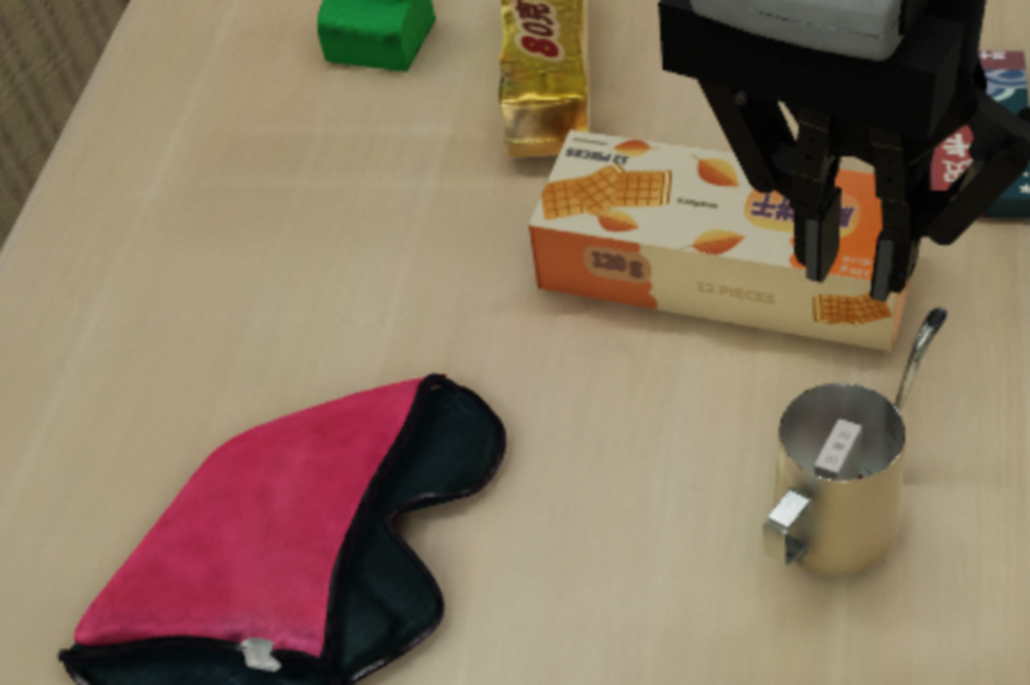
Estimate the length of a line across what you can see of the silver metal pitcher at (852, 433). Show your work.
Actual size: about 6.6 cm
Edges: (780, 417), (904, 446)
Apparent size = sqrt((904 - 780)^2 + (446 - 417)^2) = 127 px
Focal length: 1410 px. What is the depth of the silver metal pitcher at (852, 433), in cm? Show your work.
Depth = focal length * actual size / apparent size = 1410 * 6.6 / 127 = 73.3 cm
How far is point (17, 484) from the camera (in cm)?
79.5
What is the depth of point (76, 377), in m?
0.839
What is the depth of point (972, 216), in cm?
53.4
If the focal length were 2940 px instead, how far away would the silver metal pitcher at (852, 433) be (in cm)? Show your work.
Depth = focal length * actual size / apparent size = 2940 * 6.6 / 127 = 152.8 cm
